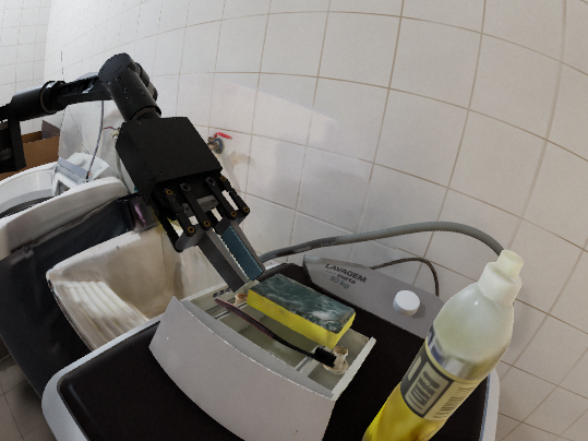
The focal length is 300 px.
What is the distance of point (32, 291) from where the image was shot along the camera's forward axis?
650mm

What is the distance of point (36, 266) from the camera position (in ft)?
2.154

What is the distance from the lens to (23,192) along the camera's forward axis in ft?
2.964

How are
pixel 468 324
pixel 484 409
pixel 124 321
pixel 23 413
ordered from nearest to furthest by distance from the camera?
1. pixel 468 324
2. pixel 484 409
3. pixel 124 321
4. pixel 23 413

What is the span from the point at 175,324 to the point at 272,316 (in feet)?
0.371

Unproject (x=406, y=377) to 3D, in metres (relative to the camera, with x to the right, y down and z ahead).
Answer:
(0.090, 0.121, 0.198)

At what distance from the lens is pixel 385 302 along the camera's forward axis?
18.44 inches

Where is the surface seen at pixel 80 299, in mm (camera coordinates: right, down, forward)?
(-554, 188, 604)

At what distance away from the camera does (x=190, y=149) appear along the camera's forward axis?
12.58 inches

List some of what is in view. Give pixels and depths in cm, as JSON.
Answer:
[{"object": "yellow detergent bottle", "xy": [445, 376], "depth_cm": 15.7}, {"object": "grey drain hose", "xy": [424, 226], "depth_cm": 46.4}]

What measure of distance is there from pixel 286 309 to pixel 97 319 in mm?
528

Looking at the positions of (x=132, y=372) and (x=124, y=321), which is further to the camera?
(x=124, y=321)

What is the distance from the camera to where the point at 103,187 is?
2.719ft

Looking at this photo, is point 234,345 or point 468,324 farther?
point 234,345

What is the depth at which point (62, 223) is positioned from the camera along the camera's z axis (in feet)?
2.346

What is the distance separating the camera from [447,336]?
15.8 centimetres

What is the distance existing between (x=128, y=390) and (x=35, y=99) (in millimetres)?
503

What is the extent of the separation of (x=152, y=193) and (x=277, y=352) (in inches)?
9.10
